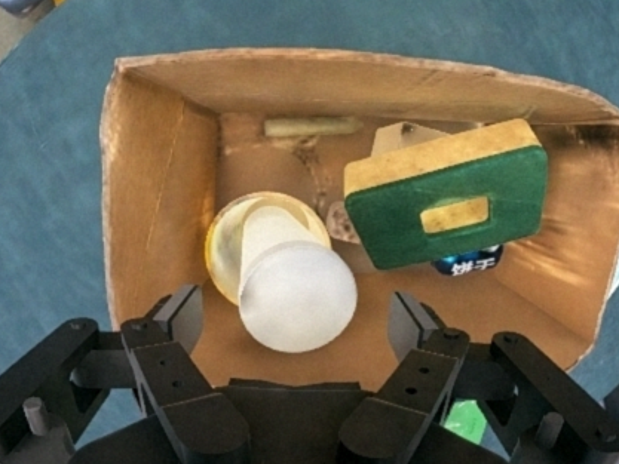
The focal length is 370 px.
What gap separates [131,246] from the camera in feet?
0.487

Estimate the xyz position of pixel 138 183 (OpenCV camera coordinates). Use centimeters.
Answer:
(-7.5, -2.0, 14.9)

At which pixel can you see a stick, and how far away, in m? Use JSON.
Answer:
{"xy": [299, 125], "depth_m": 0.255}

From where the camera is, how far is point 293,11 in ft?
0.829

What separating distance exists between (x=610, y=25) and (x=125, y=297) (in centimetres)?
48.0

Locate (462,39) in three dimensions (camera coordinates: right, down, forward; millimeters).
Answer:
(129, -157, 260)

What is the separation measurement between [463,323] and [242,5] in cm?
27.7

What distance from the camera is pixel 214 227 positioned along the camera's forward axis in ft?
0.675

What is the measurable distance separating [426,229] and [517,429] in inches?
5.81

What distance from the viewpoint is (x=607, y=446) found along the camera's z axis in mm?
48

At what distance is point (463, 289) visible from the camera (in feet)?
0.826

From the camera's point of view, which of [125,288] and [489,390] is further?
[125,288]

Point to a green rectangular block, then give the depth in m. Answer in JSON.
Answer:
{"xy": [496, 174], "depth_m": 0.166}

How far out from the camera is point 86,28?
0.247m

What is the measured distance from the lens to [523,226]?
0.194 meters

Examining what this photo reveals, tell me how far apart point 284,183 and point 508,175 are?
162 mm

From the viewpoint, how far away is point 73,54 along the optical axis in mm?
251

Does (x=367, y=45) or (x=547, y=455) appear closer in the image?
(x=547, y=455)

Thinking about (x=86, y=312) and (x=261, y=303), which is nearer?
(x=261, y=303)
